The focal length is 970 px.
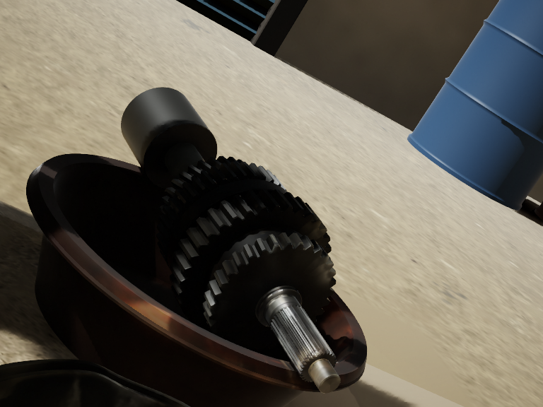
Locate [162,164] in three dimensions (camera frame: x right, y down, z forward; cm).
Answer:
(-13.5, -4.9, 120.0)

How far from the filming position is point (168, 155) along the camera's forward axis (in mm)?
1188

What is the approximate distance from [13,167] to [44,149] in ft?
0.472

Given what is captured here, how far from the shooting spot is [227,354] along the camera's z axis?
0.897m

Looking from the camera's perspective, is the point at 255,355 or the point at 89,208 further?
the point at 89,208

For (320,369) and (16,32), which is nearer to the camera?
(320,369)

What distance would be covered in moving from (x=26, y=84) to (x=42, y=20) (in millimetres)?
603

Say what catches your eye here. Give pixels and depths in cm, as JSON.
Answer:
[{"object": "splined gear shaft", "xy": [267, 278], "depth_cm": 97.8}]

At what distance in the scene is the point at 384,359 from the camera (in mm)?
1507

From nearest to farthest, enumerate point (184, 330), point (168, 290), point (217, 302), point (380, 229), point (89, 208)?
point (184, 330)
point (217, 302)
point (89, 208)
point (168, 290)
point (380, 229)

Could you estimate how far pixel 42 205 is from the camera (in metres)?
0.962

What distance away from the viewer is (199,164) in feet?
3.584

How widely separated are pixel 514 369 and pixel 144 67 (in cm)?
120.7

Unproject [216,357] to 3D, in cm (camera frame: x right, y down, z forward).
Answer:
(-5.1, 14.3, 89.5)

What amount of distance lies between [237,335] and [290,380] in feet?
0.322

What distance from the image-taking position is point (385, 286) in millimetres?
1886

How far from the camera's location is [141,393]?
683mm

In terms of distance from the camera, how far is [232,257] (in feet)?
3.165
